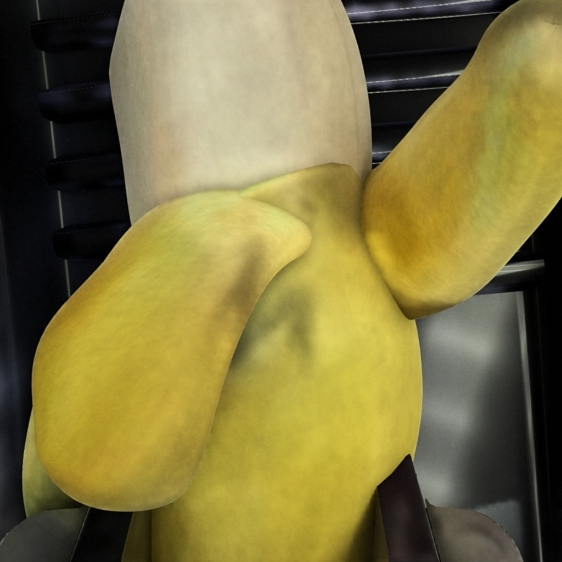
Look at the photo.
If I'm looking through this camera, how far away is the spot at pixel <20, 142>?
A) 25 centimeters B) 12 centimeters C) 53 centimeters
B) 12 centimeters
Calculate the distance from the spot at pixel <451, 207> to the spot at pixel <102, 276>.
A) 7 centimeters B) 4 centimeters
B) 4 centimeters
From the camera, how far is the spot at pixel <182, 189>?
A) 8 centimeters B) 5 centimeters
A) 8 centimeters
